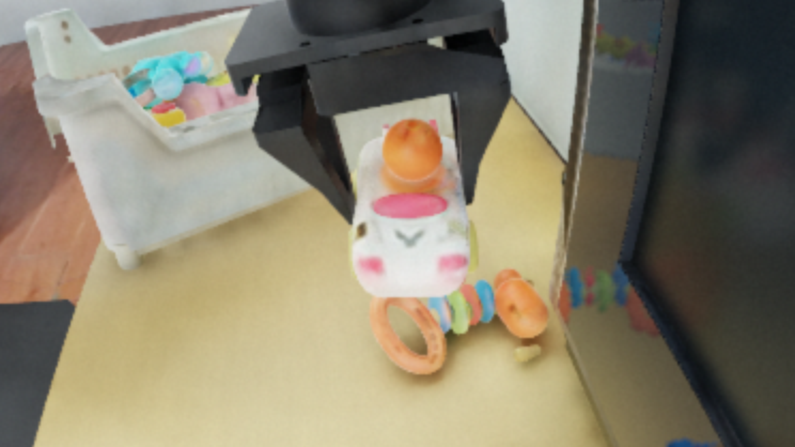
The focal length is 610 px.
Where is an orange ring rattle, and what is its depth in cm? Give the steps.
Position in the image: (477, 302)
Endpoints: (376, 340), (544, 304)
Size in pixels = √((544 - 376)² + (340 - 304)²) = 172 px
Physical size ≈ 10.8 cm
Distance from the camera = focal length · physical size / size in pixels = 610 · 10.8 / 172 = 38.3 cm
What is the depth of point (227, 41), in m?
0.678
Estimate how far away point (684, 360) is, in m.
0.204
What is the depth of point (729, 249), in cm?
17.9
